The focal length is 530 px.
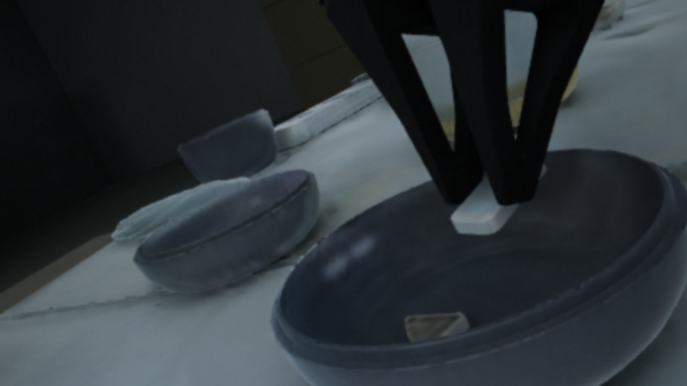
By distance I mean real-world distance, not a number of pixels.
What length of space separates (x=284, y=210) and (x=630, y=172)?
0.209m

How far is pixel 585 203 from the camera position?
0.705ft

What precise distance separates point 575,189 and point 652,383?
0.310ft

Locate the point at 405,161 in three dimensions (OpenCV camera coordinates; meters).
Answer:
(0.055, -0.028, 0.480)

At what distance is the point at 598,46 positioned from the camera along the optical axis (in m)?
0.628

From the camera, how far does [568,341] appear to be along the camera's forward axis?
0.398 feet

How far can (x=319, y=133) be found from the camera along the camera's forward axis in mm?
890

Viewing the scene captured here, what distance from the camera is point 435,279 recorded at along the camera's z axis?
238 mm

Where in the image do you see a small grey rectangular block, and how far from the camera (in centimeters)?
(484,204), 16.9 centimeters

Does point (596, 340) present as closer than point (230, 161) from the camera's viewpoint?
Yes

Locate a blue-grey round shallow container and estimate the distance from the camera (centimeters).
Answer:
(253, 238), 33.2 centimeters

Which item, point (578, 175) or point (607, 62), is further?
point (607, 62)

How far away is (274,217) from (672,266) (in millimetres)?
242

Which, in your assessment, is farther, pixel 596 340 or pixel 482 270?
pixel 482 270

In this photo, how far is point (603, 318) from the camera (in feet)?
0.400

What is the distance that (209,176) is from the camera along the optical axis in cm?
75.0

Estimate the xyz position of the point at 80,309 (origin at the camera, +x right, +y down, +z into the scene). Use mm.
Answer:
(-231, 102, 469)

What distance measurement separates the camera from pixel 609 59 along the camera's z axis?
539 mm

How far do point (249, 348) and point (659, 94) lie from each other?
32.0 centimetres
